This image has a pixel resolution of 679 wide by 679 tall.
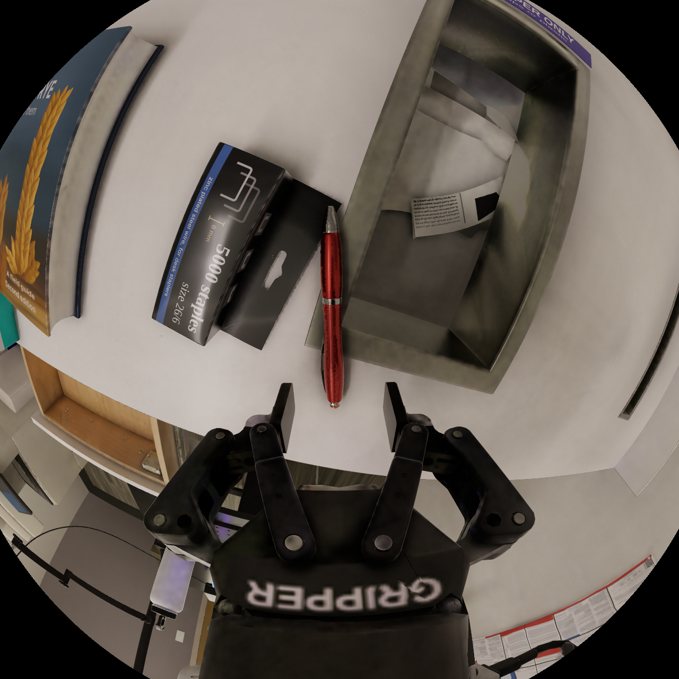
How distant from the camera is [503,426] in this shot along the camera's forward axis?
0.731 ft

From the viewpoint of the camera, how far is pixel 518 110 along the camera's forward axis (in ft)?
0.823

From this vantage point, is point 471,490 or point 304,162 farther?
point 304,162

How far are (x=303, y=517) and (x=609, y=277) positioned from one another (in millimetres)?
310

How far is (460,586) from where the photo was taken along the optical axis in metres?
0.049

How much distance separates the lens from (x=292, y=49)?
3.74 inches

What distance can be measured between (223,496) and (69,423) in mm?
588

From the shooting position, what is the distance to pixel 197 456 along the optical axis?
0.092 metres

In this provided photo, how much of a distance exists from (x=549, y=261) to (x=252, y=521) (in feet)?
0.792

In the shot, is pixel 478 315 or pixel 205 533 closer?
pixel 205 533

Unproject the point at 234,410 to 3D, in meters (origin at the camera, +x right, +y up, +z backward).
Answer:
(-0.085, -0.058, -0.201)

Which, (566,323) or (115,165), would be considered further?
(566,323)

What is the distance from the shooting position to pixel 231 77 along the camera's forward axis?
101 mm

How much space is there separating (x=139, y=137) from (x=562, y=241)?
322mm

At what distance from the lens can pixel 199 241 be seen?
0.119m

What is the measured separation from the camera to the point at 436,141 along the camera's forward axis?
23.9 cm

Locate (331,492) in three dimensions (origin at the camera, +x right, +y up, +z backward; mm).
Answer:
(-3, -55, -86)
